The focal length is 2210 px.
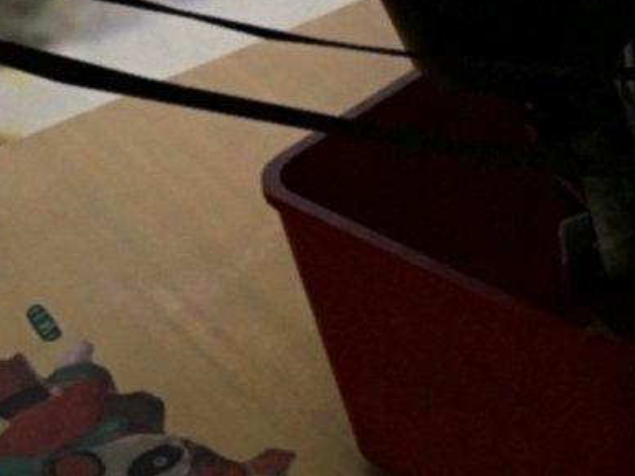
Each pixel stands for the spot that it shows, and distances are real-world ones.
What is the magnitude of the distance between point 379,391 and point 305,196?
0.179ft

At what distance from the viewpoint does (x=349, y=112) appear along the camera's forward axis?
584mm

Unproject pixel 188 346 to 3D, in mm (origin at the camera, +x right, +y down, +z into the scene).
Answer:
(-39, 33, 668)

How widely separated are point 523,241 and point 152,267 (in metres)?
0.129

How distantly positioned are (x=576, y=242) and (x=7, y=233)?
0.888ft

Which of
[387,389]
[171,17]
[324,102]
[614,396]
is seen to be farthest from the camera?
[171,17]

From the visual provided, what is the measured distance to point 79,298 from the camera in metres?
0.696

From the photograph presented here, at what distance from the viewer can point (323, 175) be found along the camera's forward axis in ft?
1.899

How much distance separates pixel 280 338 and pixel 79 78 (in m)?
0.253

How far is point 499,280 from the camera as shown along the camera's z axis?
0.639 m

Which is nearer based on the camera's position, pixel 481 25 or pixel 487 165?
pixel 481 25

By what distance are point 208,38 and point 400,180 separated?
100.7 cm

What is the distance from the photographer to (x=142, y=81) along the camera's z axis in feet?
1.376

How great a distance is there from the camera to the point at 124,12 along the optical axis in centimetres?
162.7

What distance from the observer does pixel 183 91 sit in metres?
0.418

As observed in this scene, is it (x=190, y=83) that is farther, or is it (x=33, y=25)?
(x=33, y=25)

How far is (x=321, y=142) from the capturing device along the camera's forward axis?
0.575 metres

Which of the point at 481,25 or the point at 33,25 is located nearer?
the point at 481,25

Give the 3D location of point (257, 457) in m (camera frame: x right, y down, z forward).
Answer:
(-0.017, 0.062, 0.622)

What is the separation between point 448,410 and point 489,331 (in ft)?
0.145

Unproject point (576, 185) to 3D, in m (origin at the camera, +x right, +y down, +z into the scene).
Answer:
(0.061, -0.012, 0.523)

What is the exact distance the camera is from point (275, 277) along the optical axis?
2.270 feet

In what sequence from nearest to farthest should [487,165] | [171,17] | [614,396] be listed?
[614,396] < [487,165] < [171,17]
